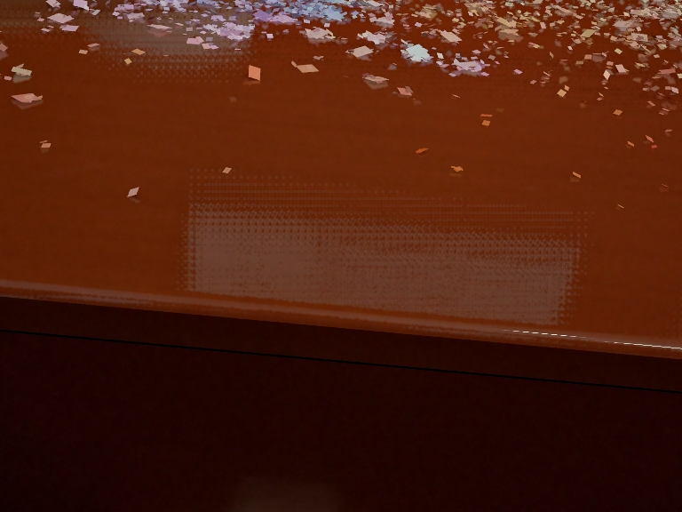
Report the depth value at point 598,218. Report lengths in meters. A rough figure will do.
0.09 m
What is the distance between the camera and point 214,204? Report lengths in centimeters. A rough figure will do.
9 cm
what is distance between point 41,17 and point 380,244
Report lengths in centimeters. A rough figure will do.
8 cm
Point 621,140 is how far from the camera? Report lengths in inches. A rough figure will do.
4 in
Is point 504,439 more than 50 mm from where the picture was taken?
Yes
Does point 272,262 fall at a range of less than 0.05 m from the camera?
No
